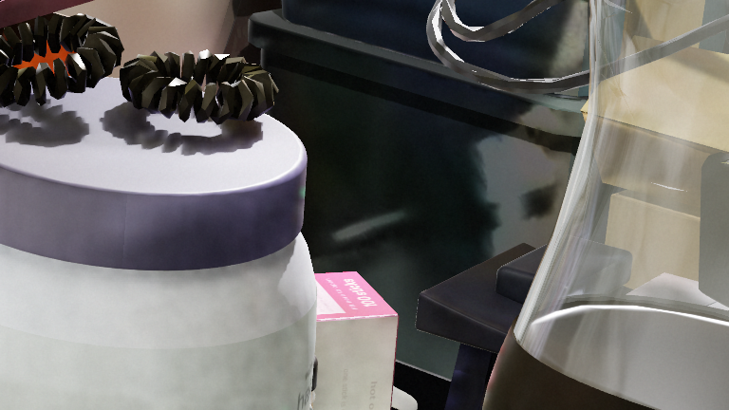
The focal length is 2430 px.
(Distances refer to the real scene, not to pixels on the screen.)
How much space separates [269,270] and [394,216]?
240.8 centimetres

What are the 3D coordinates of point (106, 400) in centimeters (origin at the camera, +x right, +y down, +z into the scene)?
(-5.8, 4.4, 54.6)

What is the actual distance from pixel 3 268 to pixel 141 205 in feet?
0.119

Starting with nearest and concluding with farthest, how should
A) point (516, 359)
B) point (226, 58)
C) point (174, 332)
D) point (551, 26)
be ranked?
1. point (516, 359)
2. point (174, 332)
3. point (226, 58)
4. point (551, 26)

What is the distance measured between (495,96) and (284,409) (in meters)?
2.261

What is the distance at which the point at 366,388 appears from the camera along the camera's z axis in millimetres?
1198

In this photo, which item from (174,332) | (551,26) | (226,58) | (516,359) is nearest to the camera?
(516,359)

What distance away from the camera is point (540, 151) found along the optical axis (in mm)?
2816

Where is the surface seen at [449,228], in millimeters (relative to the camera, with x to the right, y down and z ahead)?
(102, 28, 2923)

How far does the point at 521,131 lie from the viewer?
282.6cm

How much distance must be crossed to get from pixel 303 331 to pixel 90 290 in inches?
2.31

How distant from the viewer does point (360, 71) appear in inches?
115.70

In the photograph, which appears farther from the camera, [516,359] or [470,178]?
[470,178]

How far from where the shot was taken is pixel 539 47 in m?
2.799

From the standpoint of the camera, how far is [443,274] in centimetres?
294.4

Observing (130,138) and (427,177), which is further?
(427,177)

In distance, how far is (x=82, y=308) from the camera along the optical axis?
54.2cm

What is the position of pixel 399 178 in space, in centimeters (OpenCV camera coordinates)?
(4.2, -3.2, 295.4)

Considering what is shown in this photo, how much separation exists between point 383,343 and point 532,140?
64.70 inches

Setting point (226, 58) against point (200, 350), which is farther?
point (226, 58)

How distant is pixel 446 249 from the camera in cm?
293.3

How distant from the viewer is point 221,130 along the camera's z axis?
1.929 ft

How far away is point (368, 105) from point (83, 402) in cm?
241.9
